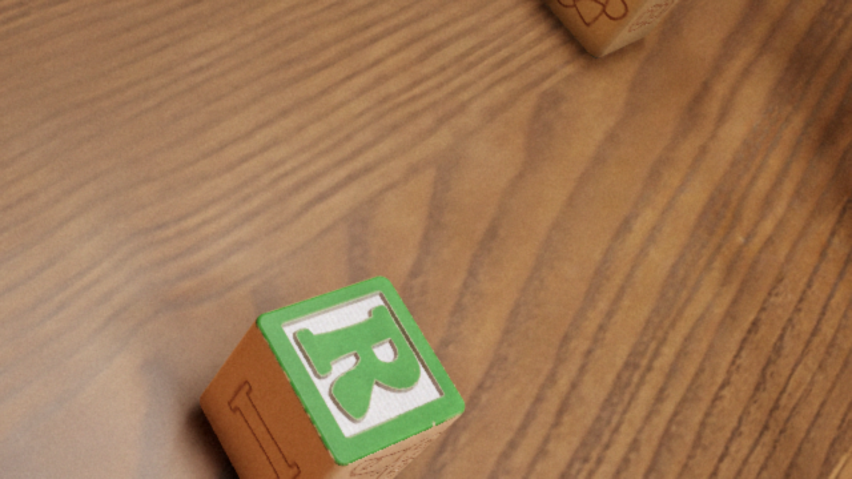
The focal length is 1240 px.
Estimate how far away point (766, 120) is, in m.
0.373
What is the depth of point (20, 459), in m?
0.208
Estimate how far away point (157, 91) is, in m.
0.267
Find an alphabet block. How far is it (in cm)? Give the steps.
Location: (302, 366)
Edge pixels: (229, 456), (423, 336)
Size in pixels = √((423 - 229)² + (456 - 336)²) = 228 px
Actual size ≈ 4.1 cm
Depth = focal length · actual size / size in pixels = 1240 · 4.1 / 228 = 22.3 cm
